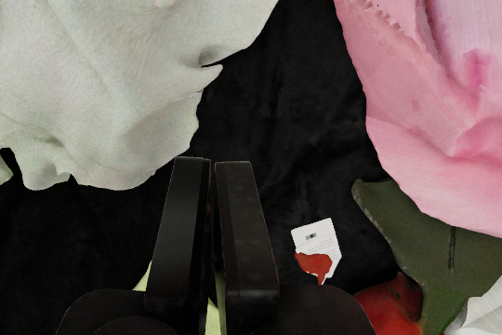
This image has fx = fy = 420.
The approach depth from the fingertips to the surface at 500,201 is about 13.3 cm.
The gap between the jaw tips and the surface at 442,45 is about 19.6 cm.
Aligning the TCP with the surface at 500,201 requires a shift to the right.
